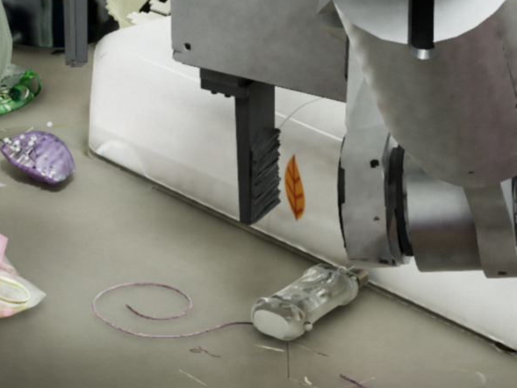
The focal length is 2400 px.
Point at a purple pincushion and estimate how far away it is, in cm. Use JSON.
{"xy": [40, 148], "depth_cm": 150.8}
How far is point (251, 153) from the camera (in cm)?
126.6
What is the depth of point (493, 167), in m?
0.884
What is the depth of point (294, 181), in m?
1.418
